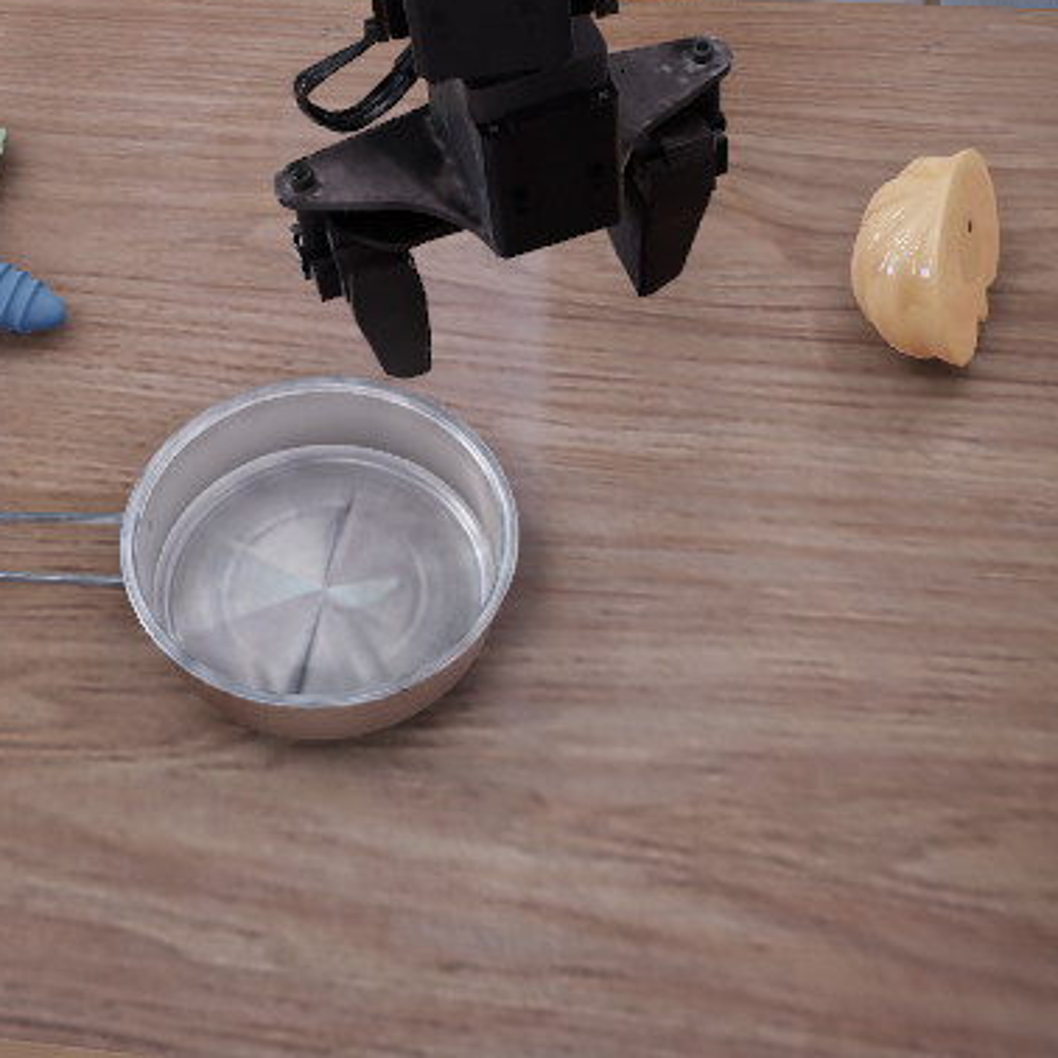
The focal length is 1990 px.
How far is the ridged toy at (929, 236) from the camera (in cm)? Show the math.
Actual span ≈ 5.3 cm
Edge pixels: (906, 352), (945, 157)
Apparent span = √((945 - 906)² + (352 - 157)²) = 199 px
Depth = focal length × actual span / apparent span = 1990 × 5.3 / 199 = 53.0 cm
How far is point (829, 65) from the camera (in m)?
0.623
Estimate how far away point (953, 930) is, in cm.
44.8
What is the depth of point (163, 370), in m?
0.572
